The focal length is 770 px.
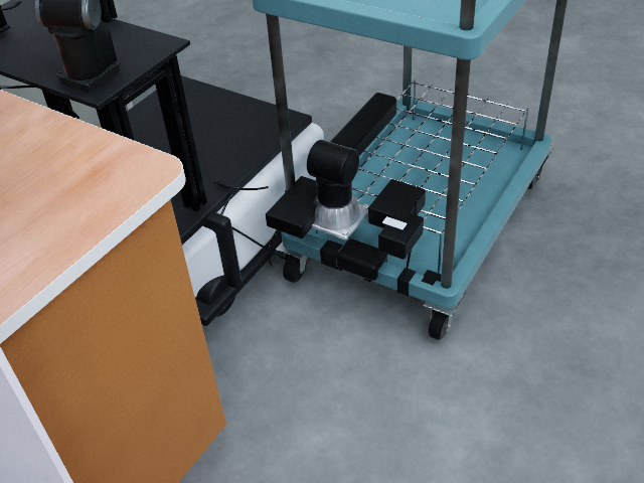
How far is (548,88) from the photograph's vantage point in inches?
79.92

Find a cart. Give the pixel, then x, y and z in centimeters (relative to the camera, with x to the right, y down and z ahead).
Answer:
(409, 235), at (18.8, -1.2, 166.0)

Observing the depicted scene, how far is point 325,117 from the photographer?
2.569m

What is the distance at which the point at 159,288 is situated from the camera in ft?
4.335

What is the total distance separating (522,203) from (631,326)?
0.496 metres

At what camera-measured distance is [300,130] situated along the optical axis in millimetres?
2022

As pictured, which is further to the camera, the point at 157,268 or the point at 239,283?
the point at 239,283

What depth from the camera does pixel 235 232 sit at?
185.2 cm

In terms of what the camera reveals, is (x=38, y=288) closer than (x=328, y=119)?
Yes

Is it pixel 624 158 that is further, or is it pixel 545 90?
pixel 624 158

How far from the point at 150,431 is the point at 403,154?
110.4 centimetres

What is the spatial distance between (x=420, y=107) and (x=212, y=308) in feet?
2.981

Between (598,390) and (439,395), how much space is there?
354mm

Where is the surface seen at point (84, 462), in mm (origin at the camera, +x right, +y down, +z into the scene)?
(-403, 374, 1304)

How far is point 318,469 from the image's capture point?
5.310 feet

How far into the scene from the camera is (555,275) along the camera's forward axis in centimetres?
198.6

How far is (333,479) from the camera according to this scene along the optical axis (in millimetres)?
1600

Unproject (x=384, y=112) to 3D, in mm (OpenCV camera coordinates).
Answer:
(145, -297, 1771)
